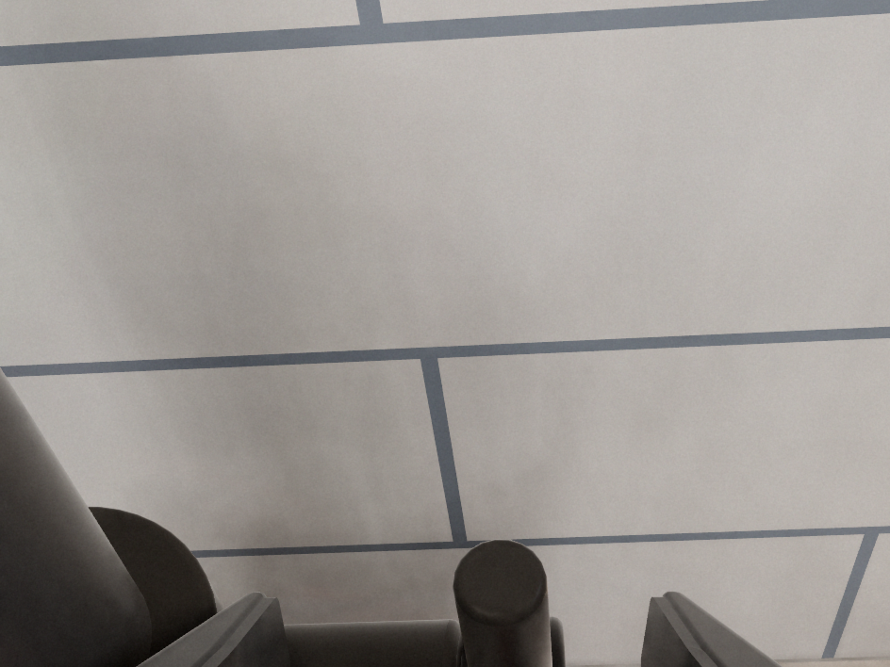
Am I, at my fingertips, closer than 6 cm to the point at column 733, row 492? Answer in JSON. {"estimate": true}
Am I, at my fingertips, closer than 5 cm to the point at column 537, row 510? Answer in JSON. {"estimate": true}
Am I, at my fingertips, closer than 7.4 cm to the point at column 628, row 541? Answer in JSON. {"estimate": true}
